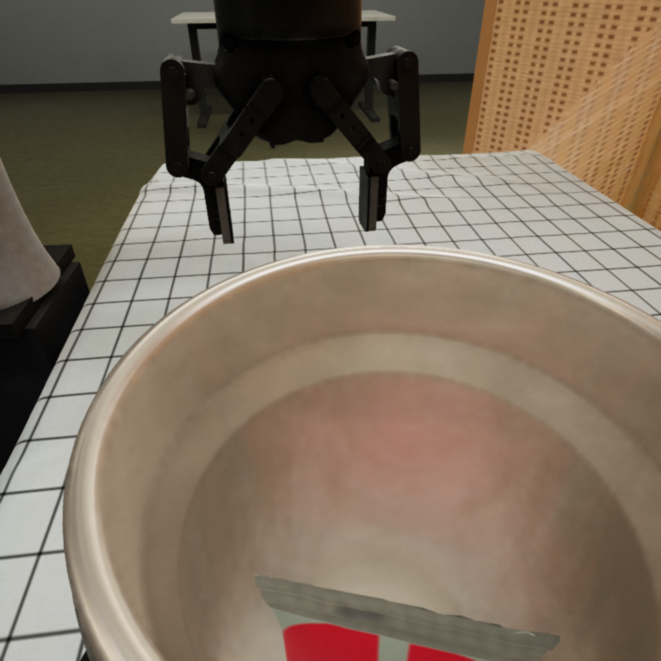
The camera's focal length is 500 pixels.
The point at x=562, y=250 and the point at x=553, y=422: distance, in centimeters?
61.9 centimeters.
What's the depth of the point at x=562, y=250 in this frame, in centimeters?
62.1 centimeters.
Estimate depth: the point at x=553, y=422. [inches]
2.7 inches.
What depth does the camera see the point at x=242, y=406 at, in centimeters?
7.0 centimeters.
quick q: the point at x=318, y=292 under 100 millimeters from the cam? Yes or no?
Yes.
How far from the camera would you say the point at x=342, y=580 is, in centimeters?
11.7 centimeters.
